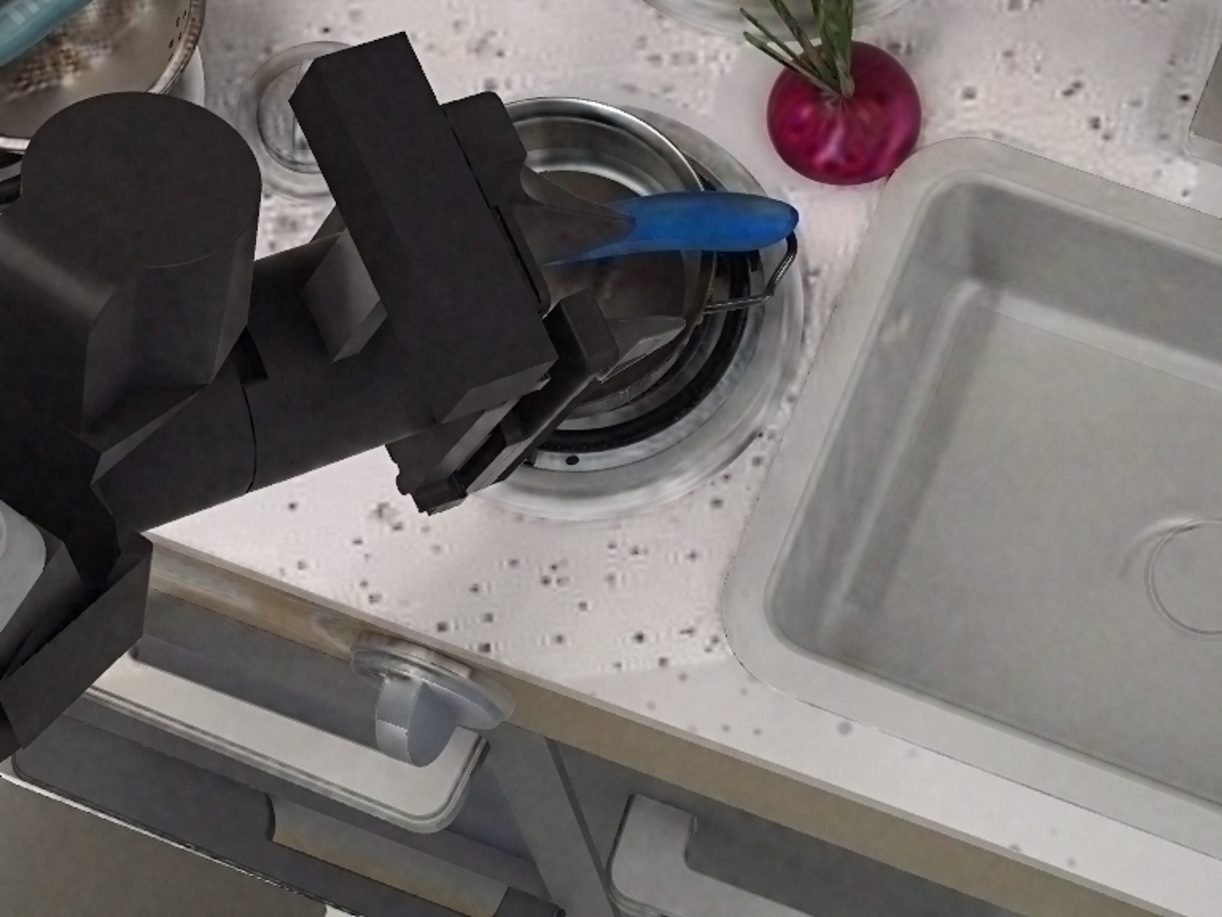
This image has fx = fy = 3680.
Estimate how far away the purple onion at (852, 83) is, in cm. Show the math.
True span ≈ 4.4 cm
Endpoints: (767, 104), (906, 70)
Span in the image = √((906 - 767)² + (104 - 70)²) = 143 px
Distance = focal length · true span / span in the image = 3680 · 4.4 / 143 = 113.2 cm
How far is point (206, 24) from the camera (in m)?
1.172
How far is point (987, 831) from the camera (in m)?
1.070
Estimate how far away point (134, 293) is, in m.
0.861
